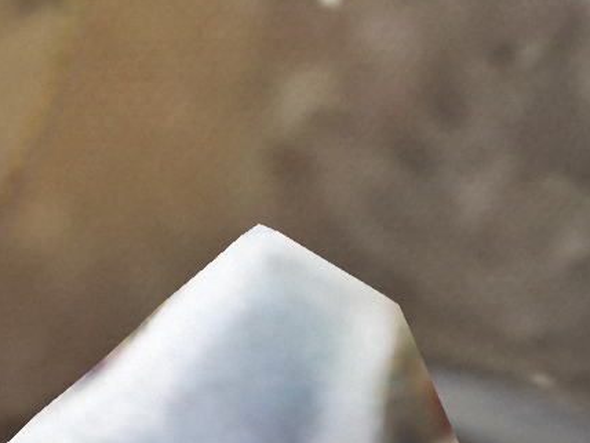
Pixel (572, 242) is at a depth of 6.2 inches.
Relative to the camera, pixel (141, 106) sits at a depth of 5.7 inches.
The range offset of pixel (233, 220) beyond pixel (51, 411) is 3.4 inches.
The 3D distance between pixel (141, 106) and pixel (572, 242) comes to 2.4 inches.
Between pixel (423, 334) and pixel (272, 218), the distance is 1.0 inches.
